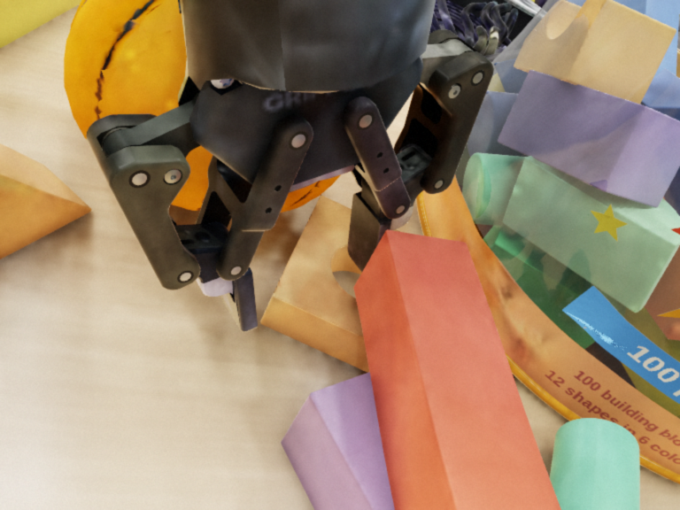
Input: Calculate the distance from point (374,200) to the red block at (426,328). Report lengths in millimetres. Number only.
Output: 64
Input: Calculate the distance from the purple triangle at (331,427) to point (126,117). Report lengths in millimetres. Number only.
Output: 123
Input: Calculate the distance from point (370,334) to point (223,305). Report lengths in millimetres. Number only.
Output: 76
